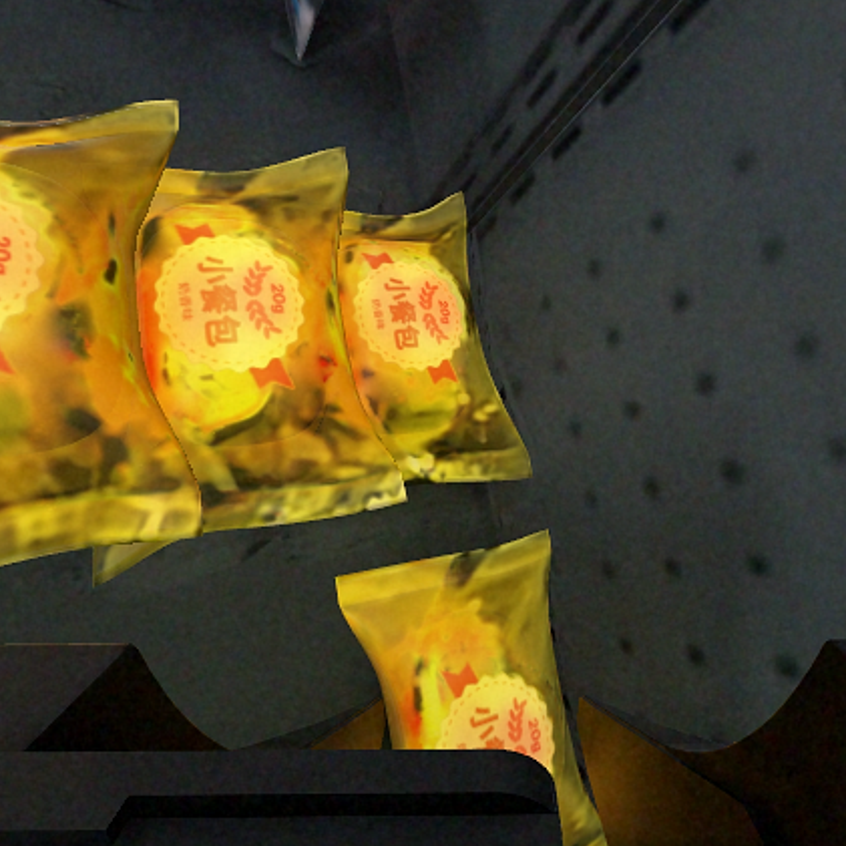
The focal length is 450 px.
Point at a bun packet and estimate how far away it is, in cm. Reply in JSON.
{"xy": [252, 412], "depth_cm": 12.6}
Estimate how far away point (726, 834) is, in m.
0.062
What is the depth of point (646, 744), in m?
0.088
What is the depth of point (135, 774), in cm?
3.2
